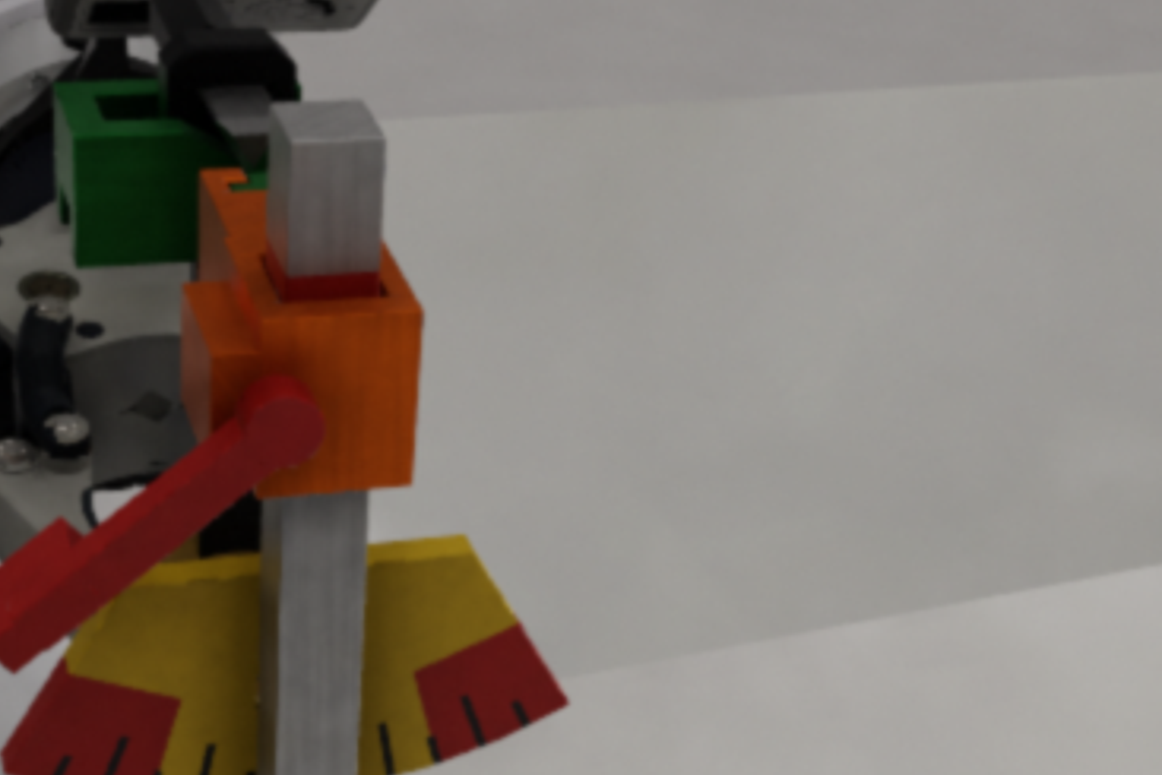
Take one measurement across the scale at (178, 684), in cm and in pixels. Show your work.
Actual span ≈ 3.4 cm
Opposite edges: (48, 678), (258, 678)
Apparent span = 258 − 48 = 210 px
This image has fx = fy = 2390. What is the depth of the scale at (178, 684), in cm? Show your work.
Depth = focal length × actual span ÷ apparent span = 2390 × 3.4 ÷ 210 = 38.7 cm
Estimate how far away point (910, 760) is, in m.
0.708
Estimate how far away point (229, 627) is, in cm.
39.1
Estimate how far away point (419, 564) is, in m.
0.396
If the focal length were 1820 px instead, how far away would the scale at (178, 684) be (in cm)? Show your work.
Depth = focal length × actual span ÷ apparent span = 1820 × 3.4 ÷ 210 = 29.5 cm
